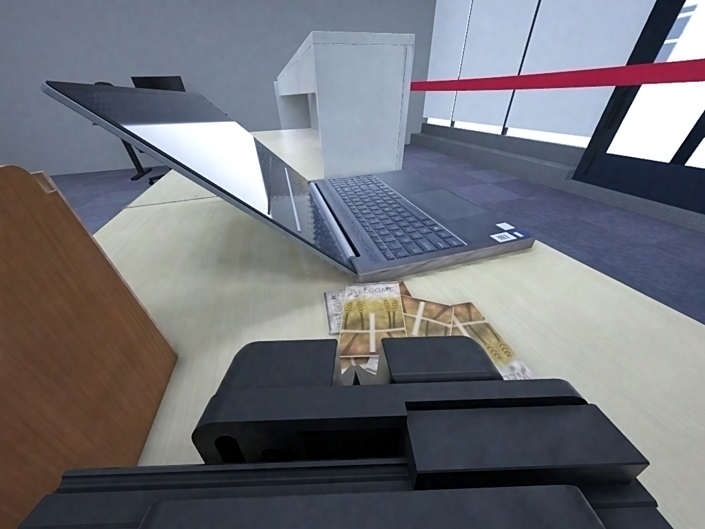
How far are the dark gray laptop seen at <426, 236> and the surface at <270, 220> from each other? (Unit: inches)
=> 8in
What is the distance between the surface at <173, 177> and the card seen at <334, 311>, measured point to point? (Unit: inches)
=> 27in
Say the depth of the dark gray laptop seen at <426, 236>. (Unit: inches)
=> 12in
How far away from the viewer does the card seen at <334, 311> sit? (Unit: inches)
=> 9in
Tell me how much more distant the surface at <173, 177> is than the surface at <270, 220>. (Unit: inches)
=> 18in
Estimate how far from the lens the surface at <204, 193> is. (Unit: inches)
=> 21in
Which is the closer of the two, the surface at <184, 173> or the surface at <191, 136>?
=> The surface at <184, 173>
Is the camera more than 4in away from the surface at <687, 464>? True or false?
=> True
